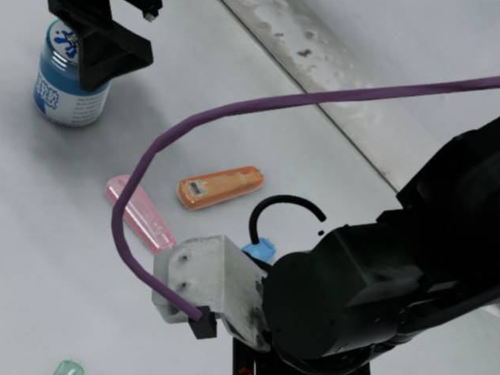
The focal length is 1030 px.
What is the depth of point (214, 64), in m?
1.04
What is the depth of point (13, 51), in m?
0.96
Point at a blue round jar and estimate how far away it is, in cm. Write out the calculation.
Location: (67, 99)
Edge pixels: (35, 78), (102, 109)
Size in the image = √((102 − 35)² + (109 − 78)²) = 74 px
Physical size ≈ 6.5 cm
Distance from the camera = focal length × physical size ÷ size in the image = 1030 × 6.5 ÷ 74 = 90.5 cm
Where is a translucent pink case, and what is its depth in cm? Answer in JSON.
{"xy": [153, 227], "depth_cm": 88.2}
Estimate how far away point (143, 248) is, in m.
0.88
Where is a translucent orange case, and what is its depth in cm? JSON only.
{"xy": [221, 191], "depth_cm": 92.8}
